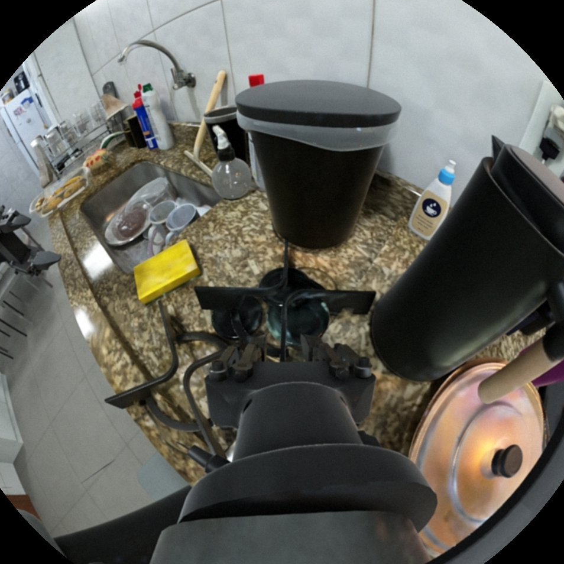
The direct distance between the black bin at column 313, row 200 and the white bottle at column 161, row 132 works out to 70.3 cm.
Along the camera's viewing axis, the black stove grate at column 360, row 302 is 29.0 cm out.
The black bin at column 313, row 200 has a depth from the camera of 29.2 cm.
